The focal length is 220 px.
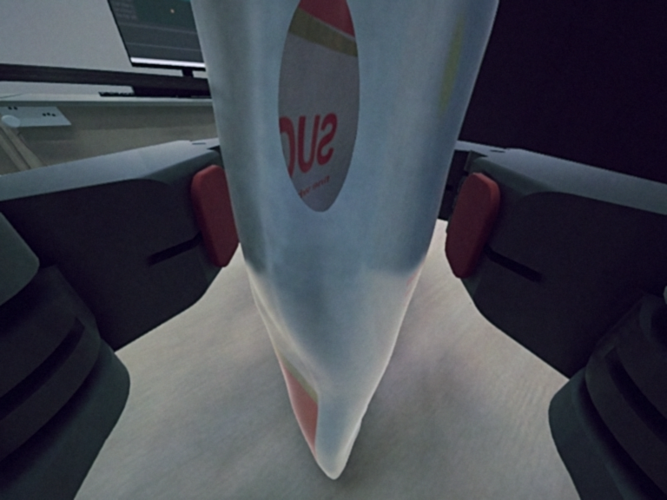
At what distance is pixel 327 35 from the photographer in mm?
77

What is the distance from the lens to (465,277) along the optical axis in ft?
0.251

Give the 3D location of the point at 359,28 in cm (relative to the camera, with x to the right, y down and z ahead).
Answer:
(0.1, -1.3, 1.3)

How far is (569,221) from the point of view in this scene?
0.048 m

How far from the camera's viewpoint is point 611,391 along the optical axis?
35mm

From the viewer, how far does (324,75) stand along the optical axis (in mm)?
83

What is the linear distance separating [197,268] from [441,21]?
77 millimetres

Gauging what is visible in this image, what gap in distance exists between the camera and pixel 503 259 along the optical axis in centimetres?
6.5

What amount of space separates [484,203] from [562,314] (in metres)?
0.033

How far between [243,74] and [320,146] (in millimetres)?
89

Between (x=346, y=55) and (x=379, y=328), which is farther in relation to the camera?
(x=346, y=55)

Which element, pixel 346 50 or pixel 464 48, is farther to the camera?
pixel 346 50

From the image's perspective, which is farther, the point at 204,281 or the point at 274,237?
the point at 204,281

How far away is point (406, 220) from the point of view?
3.0cm

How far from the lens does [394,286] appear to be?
0.038m

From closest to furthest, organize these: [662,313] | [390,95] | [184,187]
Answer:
1. [390,95]
2. [662,313]
3. [184,187]

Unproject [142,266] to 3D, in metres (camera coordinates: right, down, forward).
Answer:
(-0.049, 0.004, 0.058)

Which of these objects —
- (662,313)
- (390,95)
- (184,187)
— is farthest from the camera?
(184,187)

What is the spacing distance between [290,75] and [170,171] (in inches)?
1.68

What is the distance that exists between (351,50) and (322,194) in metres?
0.061

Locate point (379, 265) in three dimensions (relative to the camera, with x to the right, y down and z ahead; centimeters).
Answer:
(0.6, 0.2, 2.9)

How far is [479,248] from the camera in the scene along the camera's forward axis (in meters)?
0.069

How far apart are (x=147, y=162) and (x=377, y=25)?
0.257 ft
